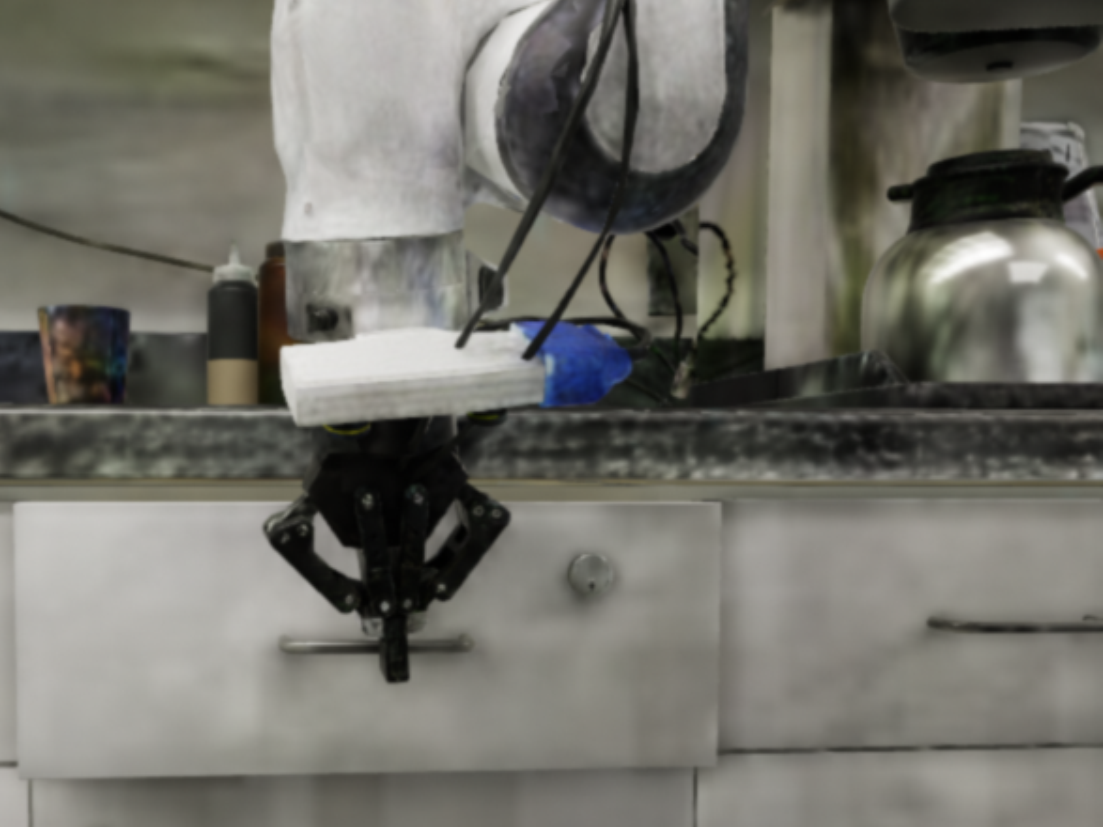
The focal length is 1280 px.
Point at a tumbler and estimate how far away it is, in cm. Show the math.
Location: (100, 337)
Opposite edges: (43, 354), (127, 354)
Size in the image = 127 - 43 = 84 px
Actual size: about 7.8 cm
Depth = focal length * actual size / size in the image = 1280 * 7.8 / 84 = 118.9 cm
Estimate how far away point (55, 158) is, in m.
1.32
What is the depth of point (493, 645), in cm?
72.9
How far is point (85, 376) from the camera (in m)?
1.19
